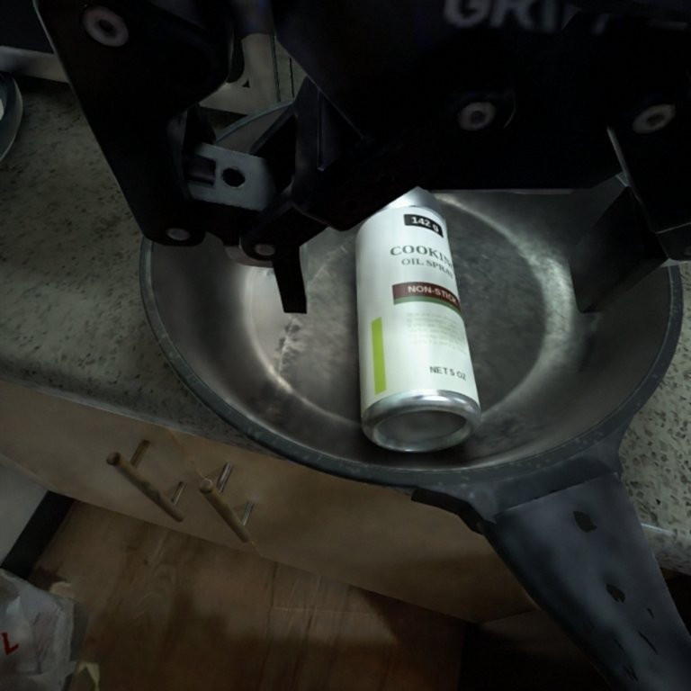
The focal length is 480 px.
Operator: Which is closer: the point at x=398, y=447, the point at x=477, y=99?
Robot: The point at x=477, y=99.
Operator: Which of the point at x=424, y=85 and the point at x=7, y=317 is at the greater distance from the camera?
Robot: The point at x=7, y=317.
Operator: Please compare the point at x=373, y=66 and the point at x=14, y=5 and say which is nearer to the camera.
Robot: The point at x=373, y=66.
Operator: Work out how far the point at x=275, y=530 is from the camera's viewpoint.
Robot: 648 mm.
